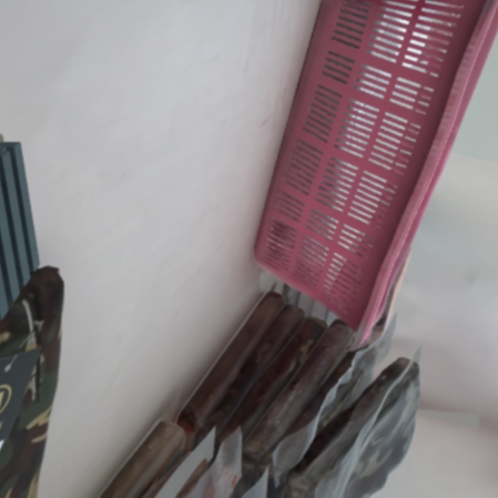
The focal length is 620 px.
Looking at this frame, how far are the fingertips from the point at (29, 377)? 0.275 m
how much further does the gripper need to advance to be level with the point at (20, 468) 0.188 m
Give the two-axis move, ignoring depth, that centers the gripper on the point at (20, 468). left 0.145 m; down 0.248 m
